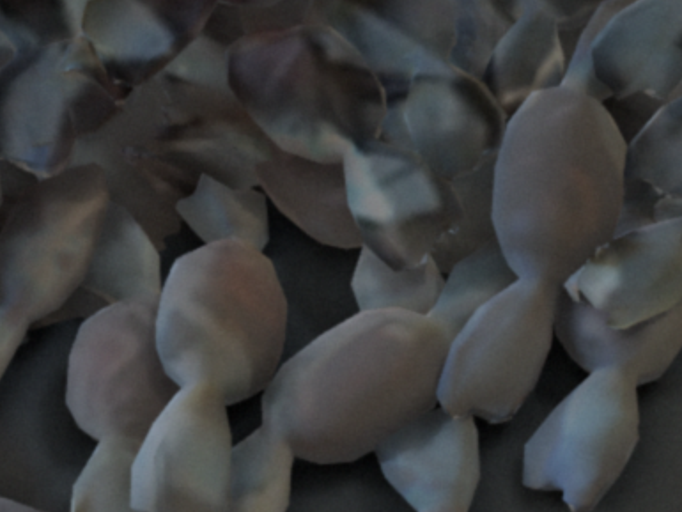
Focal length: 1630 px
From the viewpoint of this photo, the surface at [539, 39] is 0.28 metres away.
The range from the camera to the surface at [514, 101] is 0.27 metres.
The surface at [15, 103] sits 0.27 metres from the camera.
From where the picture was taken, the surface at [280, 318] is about 0.27 metres away.
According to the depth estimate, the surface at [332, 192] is 0.28 metres from the camera.
